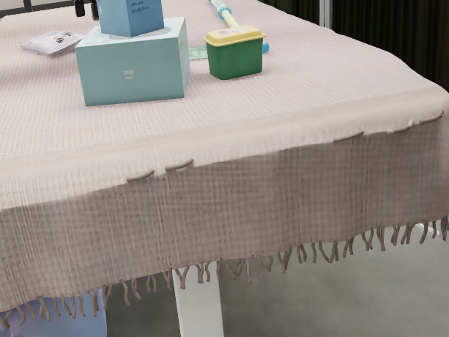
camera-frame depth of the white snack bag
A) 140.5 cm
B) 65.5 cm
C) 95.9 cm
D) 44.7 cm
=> A
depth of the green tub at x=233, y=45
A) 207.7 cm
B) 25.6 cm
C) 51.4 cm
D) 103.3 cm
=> D
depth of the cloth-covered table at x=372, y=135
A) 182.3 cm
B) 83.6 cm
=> B
